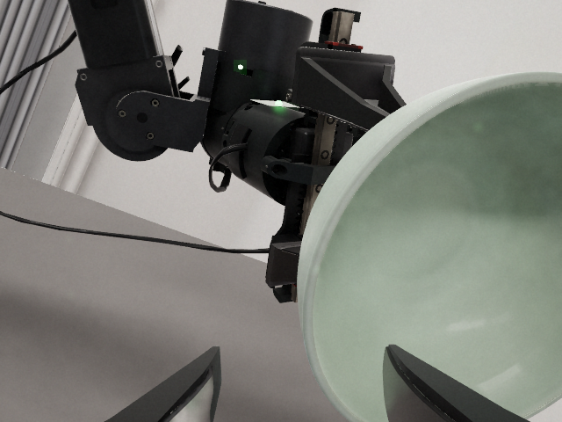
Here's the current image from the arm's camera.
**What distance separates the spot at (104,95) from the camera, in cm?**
32.3 centimetres

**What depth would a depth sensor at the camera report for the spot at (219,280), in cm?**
68.4 centimetres

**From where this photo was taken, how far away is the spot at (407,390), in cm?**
9.9 centimetres

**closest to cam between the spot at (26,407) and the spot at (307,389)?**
the spot at (26,407)

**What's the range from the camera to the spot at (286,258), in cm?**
26.0 centimetres

